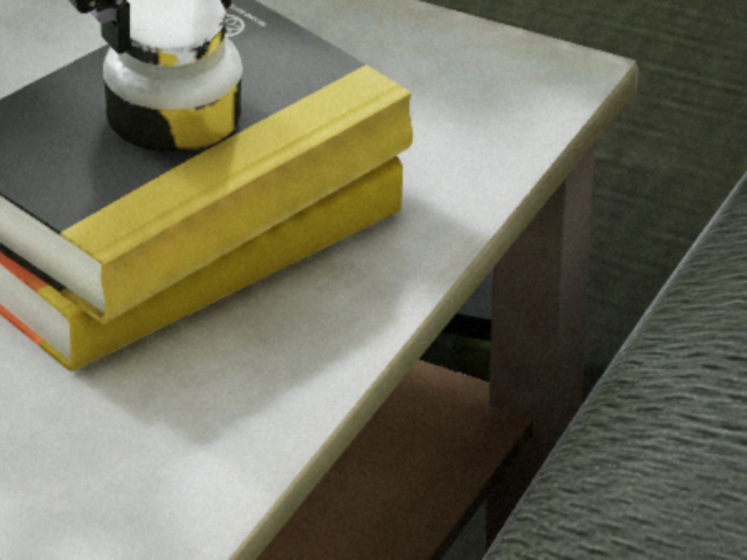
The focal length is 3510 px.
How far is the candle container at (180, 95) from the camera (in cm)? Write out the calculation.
True span ≈ 7.8 cm
Opposite edges: (106, 104), (241, 90)
Apparent span = √((241 − 106)² + (104 − 90)²) = 136 px
Depth = focal length × true span / apparent span = 3510 × 7.8 / 136 = 201.3 cm
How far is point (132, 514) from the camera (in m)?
1.88
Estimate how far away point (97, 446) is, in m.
1.93
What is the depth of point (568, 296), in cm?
228.8
